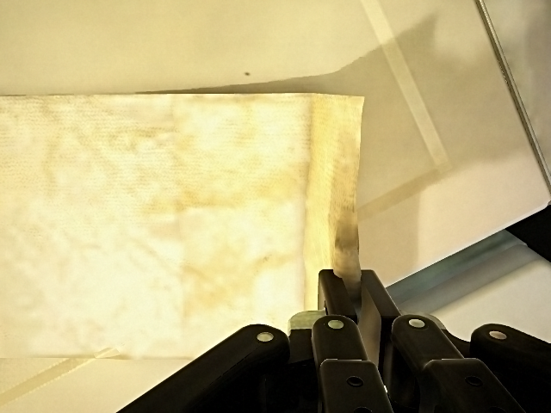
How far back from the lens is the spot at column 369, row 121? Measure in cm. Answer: 24.4
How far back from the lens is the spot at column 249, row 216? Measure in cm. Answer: 24.0
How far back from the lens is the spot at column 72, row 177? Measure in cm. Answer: 24.5
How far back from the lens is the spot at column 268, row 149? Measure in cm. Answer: 22.9
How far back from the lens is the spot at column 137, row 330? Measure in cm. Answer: 27.1
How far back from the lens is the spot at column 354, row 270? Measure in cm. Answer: 15.5
